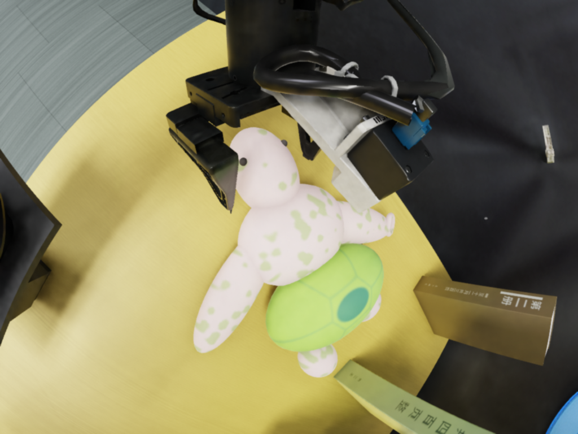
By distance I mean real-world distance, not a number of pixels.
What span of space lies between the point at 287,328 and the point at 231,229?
12.7 cm

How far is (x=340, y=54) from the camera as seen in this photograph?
86.0 centimetres

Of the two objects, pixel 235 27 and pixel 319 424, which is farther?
pixel 319 424

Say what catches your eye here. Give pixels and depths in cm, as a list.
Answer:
- green book (401, 408): 24.5 cm
- brown book (521, 339): 26.8 cm

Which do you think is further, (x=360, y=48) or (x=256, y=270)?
(x=360, y=48)

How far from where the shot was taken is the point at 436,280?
41.8 cm

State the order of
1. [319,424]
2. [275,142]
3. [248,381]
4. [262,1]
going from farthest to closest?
1. [319,424]
2. [248,381]
3. [275,142]
4. [262,1]

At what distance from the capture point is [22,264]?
0.298ft

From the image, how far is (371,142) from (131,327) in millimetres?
295

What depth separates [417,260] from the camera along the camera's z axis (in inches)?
17.55

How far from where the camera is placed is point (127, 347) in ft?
0.77

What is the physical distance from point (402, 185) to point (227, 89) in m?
0.11

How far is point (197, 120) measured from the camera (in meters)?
0.15

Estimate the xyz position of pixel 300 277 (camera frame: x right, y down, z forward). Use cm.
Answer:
(1.1, 6.0, 25.7)

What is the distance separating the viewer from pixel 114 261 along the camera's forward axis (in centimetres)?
23.6

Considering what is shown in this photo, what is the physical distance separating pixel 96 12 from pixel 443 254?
1.81 metres

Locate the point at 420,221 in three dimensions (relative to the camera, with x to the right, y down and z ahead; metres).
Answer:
(0.510, 0.019, 0.926)

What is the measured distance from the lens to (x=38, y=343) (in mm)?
181
